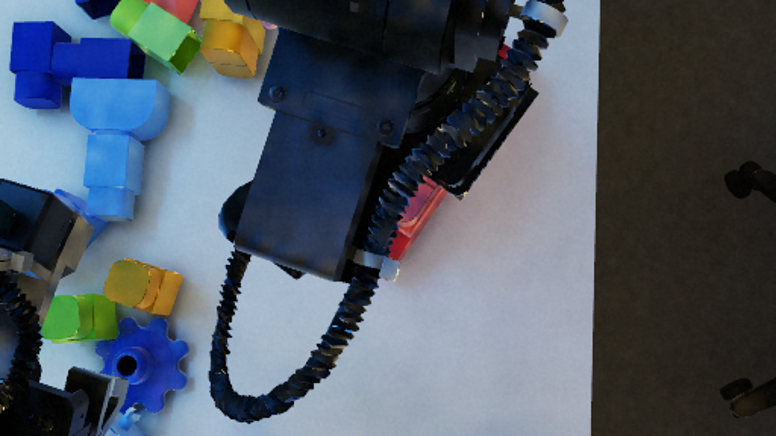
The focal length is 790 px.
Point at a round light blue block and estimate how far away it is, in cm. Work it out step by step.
Pixel: (122, 115)
Opposite edges: (69, 105), (168, 112)
Apparent size = √((168 - 69)² + (112 - 105)²) = 99 px
Real size ≈ 6.8 cm
Depth = focal length · real size / apparent size = 790 · 6.8 / 99 = 54.3 cm
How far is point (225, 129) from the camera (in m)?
0.592
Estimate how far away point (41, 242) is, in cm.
34.3
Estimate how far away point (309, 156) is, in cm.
26.0
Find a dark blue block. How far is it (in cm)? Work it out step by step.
Pixel: (87, 52)
Opposite edges: (51, 62), (145, 56)
Apparent size = √((145 - 51)² + (62 - 56)²) = 94 px
Real size ≈ 6.6 cm
Depth = focal length · real size / apparent size = 790 · 6.6 / 94 = 55.5 cm
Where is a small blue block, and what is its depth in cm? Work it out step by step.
Pixel: (102, 174)
Opposite edges: (109, 220), (116, 134)
Apparent size = √((116 - 109)² + (220 - 134)²) = 86 px
Real size ≈ 6.1 cm
Depth = focal length · real size / apparent size = 790 · 6.1 / 86 = 56.0 cm
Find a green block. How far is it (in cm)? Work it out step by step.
Pixel: (161, 31)
Opposite edges: (142, 50), (168, 12)
Apparent size = √((168 - 142)² + (50 - 12)²) = 46 px
Real size ≈ 3.3 cm
Depth = focal length · real size / apparent size = 790 · 3.3 / 46 = 56.7 cm
